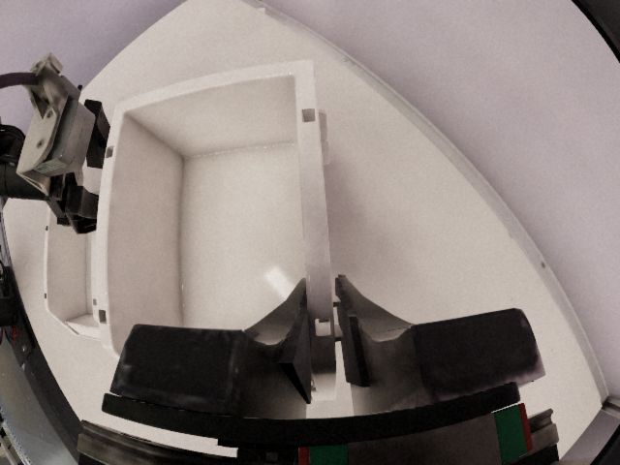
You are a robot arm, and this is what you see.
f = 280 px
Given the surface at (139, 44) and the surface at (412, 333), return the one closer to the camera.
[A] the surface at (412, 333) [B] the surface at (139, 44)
[A] the surface at (412, 333)
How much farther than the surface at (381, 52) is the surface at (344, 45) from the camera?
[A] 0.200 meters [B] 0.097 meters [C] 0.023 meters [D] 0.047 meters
[D] 0.047 meters
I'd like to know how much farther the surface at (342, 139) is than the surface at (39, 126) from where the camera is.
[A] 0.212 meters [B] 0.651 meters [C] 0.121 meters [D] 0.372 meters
[A] 0.212 meters
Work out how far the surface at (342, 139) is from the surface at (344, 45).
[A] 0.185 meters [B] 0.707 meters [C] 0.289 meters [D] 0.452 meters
[A] 0.185 meters
